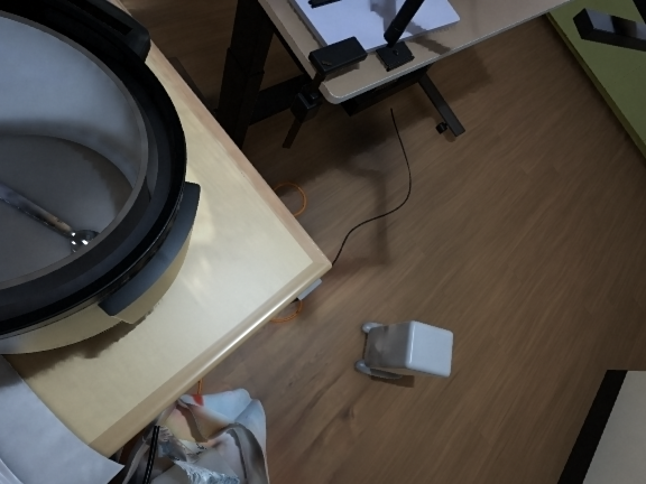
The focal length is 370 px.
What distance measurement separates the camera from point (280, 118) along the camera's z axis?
154.5 cm

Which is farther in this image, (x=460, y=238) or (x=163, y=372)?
(x=460, y=238)

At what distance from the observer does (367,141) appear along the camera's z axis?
5.468 ft

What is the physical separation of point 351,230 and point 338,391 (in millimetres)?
613

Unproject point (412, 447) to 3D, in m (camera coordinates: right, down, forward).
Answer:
(0.334, 0.762, 1.341)

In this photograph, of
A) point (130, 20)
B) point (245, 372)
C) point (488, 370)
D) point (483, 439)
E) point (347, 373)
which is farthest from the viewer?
point (488, 370)

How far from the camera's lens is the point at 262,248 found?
56.4 cm

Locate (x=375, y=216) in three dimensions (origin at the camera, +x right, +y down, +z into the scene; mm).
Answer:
(229, -108, 1568)

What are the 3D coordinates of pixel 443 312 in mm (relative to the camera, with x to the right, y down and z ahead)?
(525, 303, 1552)

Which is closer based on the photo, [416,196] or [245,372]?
[245,372]

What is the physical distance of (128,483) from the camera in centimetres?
82.2

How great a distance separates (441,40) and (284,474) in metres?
1.29

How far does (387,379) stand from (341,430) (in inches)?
9.74

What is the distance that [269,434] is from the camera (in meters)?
1.20

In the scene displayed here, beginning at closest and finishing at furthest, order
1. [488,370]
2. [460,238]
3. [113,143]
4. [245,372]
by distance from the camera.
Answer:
1. [113,143]
2. [245,372]
3. [488,370]
4. [460,238]

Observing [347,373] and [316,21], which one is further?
[347,373]

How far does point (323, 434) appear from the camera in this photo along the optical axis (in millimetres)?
1255

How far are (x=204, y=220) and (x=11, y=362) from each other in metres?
0.26

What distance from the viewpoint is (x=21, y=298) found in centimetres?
31.2

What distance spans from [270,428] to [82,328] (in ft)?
3.28

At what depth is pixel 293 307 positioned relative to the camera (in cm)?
134.2

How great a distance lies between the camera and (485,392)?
1510mm

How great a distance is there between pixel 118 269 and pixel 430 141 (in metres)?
1.75
